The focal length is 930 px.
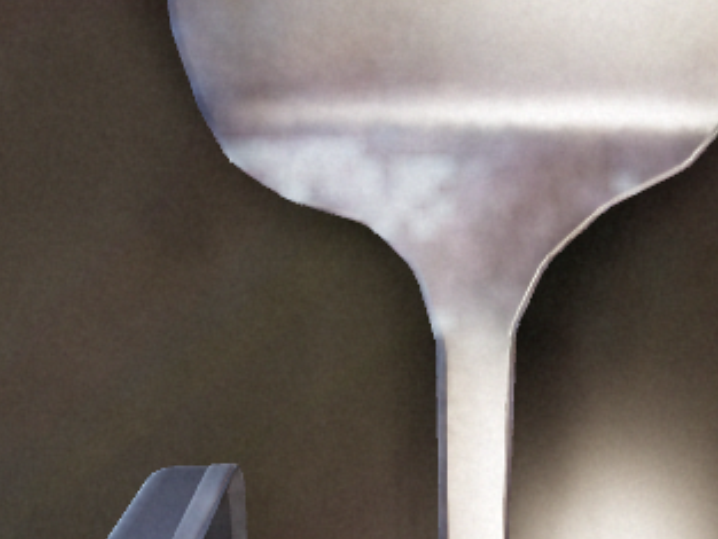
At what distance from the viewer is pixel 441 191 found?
0.345 feet

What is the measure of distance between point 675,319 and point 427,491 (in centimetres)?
3.7

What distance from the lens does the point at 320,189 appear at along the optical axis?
10.6 cm

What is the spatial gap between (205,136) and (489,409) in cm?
4.6

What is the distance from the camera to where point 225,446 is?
0.381ft

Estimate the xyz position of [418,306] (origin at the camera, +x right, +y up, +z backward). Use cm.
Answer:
(0.7, -0.4, -11.1)

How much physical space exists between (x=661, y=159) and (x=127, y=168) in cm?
6.2

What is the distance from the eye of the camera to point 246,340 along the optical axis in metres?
0.114

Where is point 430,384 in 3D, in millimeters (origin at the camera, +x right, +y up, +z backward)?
(9, -14, -113)

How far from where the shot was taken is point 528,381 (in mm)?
112

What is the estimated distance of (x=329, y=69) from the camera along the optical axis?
0.103 meters

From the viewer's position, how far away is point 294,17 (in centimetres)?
10.0

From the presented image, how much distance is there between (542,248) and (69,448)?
6.3 cm

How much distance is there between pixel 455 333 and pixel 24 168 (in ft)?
0.178

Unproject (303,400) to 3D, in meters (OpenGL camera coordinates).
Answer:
(-0.007, -0.016, -0.115)

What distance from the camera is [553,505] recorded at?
0.377 feet

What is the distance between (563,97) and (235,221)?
41 millimetres

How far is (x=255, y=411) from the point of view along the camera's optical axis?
115 millimetres
